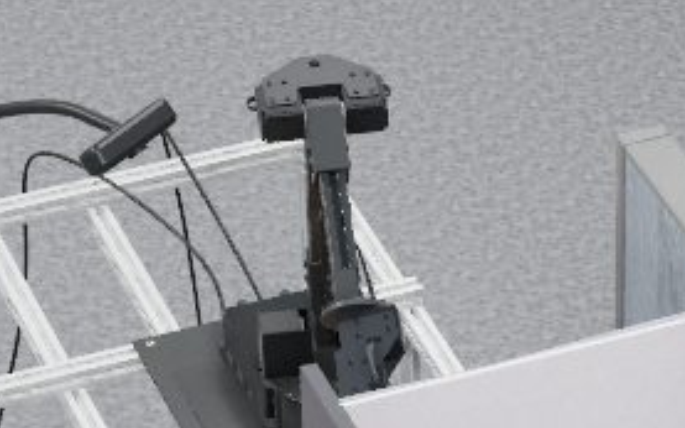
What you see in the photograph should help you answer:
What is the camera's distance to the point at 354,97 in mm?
3944

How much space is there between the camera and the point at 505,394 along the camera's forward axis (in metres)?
3.64

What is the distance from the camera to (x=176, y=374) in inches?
169.25

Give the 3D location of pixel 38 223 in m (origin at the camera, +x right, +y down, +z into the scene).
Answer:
(-0.339, 0.011, 5.541)

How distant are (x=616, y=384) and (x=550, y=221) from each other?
1.85 metres

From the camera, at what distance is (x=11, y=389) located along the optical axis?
169.23 inches

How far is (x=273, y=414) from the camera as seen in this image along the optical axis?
4.21 m

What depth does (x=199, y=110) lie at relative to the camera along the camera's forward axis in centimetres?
571.8

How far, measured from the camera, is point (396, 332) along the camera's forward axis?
384.5 centimetres

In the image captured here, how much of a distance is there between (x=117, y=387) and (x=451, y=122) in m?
0.61

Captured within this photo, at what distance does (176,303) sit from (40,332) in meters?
1.01

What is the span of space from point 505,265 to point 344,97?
152.4 cm

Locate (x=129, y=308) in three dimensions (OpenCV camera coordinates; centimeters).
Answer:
(-23.1, 10.2, 540.7)

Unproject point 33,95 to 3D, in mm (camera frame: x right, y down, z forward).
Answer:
(-358, -137, 5752)

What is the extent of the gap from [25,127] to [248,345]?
4.925ft

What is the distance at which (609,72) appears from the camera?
18.898 feet

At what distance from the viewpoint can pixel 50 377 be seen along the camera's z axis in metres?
4.31
